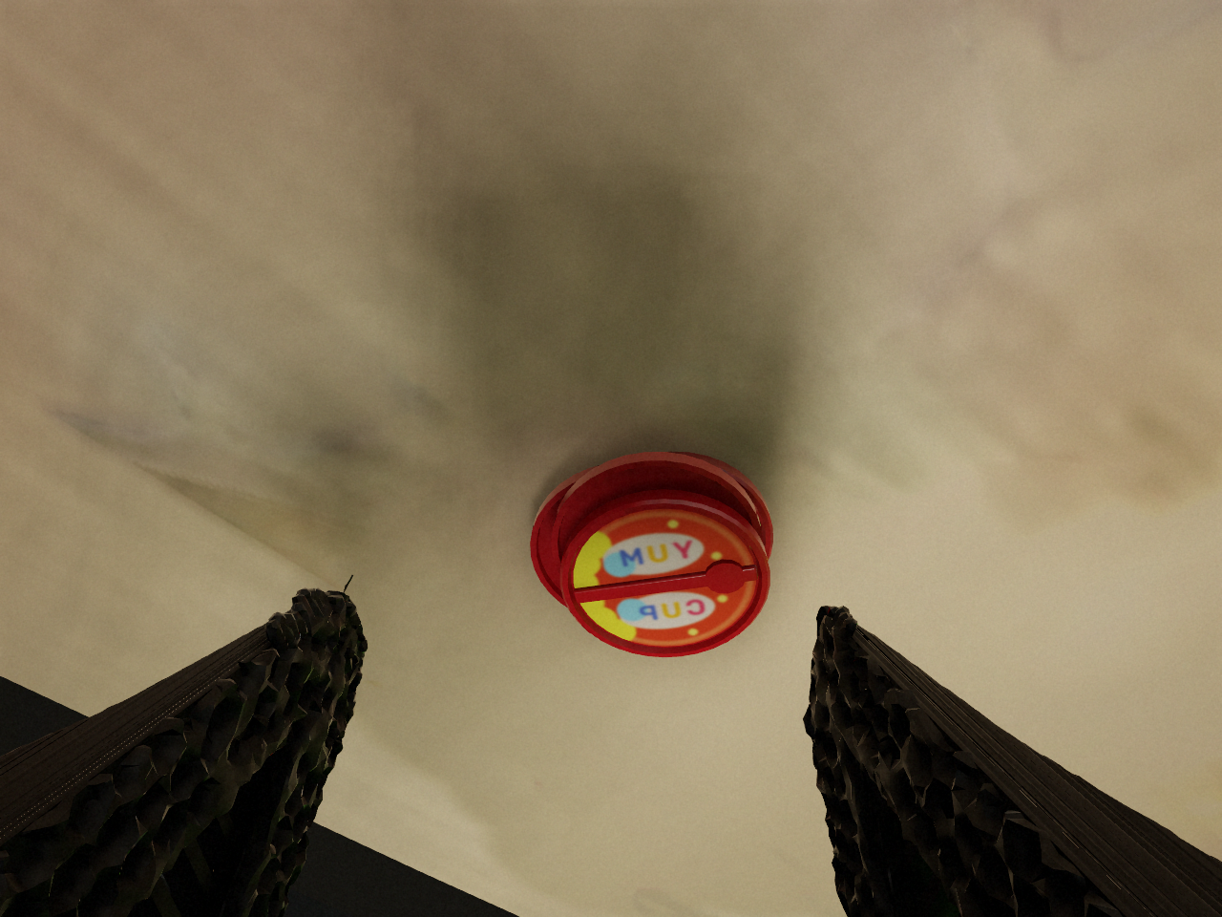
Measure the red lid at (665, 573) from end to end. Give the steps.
Actual size ≈ 4.9 cm
Endpoints: (560, 573), (770, 573)
Apparent size = 770 - 560 = 210 px
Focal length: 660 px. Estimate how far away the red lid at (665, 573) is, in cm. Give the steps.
Distance = focal length · actual size / apparent size = 660 · 4.9 / 210 = 15.4 cm
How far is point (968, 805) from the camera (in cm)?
5.7
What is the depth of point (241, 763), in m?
0.070
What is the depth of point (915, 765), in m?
0.066
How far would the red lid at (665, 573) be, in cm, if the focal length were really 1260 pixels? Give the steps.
Distance = focal length · actual size / apparent size = 1260 · 4.9 / 210 = 29.4 cm
